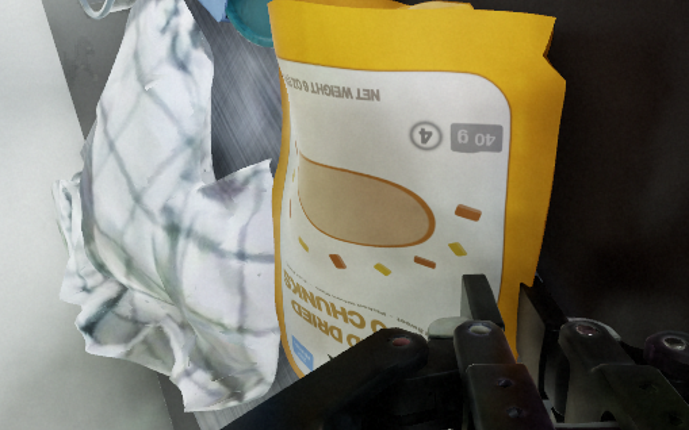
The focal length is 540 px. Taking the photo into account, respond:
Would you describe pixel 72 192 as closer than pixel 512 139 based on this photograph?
No

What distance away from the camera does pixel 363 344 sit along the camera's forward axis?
4.53 inches

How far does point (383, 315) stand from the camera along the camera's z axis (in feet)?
0.671

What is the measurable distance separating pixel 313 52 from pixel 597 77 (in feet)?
0.284

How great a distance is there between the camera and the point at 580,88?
0.162 m

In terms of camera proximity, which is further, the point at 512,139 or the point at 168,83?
the point at 168,83

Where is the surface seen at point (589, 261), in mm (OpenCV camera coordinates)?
(83, 16, 168)

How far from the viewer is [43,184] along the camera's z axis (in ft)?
1.679

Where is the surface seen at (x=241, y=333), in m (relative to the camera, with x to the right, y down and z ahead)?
(-0.048, 0.059, 0.278)

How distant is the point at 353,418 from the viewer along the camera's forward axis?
3.93 inches

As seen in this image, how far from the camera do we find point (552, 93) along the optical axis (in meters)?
0.133

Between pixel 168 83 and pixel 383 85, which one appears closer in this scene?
pixel 383 85

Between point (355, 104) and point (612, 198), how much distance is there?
85 millimetres

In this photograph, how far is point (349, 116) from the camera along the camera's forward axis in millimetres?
155

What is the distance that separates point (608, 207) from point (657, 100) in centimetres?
3.5

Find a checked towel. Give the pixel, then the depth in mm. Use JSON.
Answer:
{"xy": [149, 164], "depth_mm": 301}

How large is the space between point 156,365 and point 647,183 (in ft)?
1.024

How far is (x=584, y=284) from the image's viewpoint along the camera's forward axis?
0.171 metres
